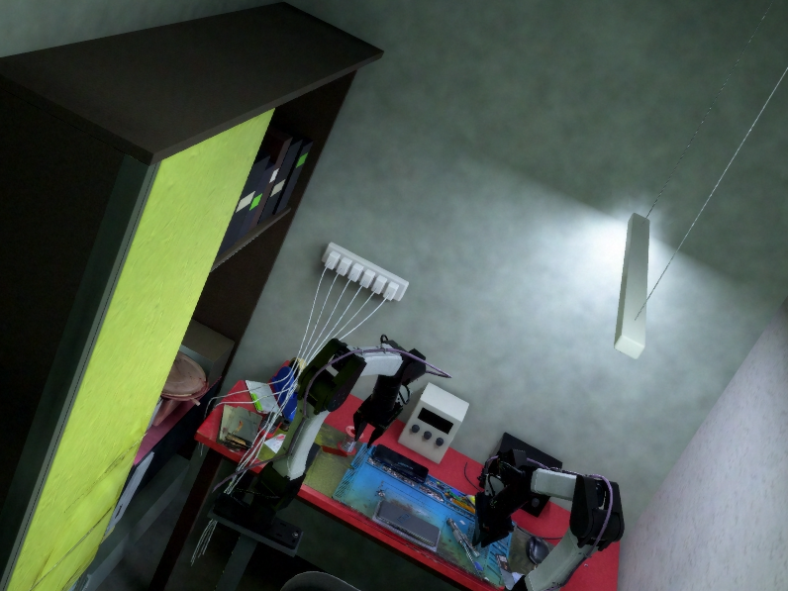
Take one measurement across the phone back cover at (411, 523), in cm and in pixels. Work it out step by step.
Real size ~ 15.4 cm
Edges: (380, 507), (437, 536)
Size in the image = sqrt((437 - 380)**2 + (536 - 507)**2) = 64 px
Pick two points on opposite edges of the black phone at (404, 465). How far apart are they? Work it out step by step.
Real size ~ 15.0 cm
Edges: (375, 450), (426, 477)
Size in the image = sqrt((426 - 375)**2 + (477 - 450)**2) = 58 px
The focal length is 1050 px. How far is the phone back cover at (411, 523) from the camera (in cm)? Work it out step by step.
Depth = focal length * real size / size in the image = 1050 * 15.4 / 64 = 252.7 cm
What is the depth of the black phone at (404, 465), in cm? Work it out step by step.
Depth = focal length * real size / size in the image = 1050 * 15.0 / 58 = 271.6 cm
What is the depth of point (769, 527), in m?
1.96
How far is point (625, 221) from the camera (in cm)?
264.9
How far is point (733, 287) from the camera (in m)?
2.62
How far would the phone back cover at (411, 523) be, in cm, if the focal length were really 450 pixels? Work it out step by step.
Depth = focal length * real size / size in the image = 450 * 15.4 / 64 = 108.3 cm
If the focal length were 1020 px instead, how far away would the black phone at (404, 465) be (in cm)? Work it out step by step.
Depth = focal length * real size / size in the image = 1020 * 15.0 / 58 = 263.8 cm
